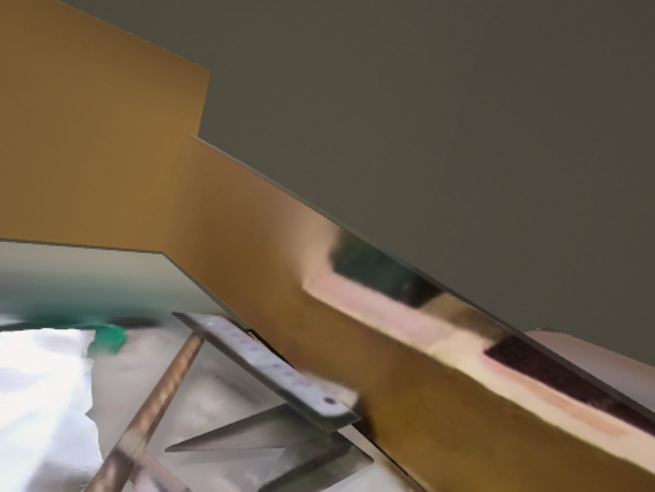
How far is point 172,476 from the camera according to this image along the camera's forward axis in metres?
0.127

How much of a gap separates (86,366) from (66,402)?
2.2 centimetres

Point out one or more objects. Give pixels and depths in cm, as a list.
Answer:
- brown rod (139,435): 13.0 cm

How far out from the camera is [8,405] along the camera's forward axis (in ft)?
0.395

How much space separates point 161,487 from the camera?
4.82 inches

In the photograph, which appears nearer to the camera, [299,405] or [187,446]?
[187,446]

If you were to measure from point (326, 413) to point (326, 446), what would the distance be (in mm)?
16

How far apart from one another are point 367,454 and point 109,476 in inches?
3.98

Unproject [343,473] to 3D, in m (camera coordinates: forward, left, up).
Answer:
(0.146, -0.006, -0.092)

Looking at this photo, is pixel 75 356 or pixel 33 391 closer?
pixel 33 391

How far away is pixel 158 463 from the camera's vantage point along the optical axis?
0.131m

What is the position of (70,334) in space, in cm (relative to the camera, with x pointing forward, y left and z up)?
(18.2, 12.7, -4.4)

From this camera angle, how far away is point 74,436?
0.407 ft

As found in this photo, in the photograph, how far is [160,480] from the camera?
4.91 inches

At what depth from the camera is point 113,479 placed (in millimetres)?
110

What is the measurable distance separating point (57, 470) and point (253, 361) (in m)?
0.097

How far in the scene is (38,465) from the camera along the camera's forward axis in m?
0.112
